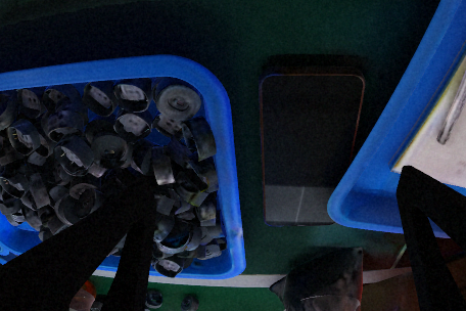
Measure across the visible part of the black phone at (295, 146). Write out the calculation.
Real span ≈ 7.0 cm
Opposite edges: (260, 146), (354, 146)
Apparent span = 354 - 260 = 94 px
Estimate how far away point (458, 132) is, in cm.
23.1
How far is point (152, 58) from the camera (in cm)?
17.8
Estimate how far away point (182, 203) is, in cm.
24.8
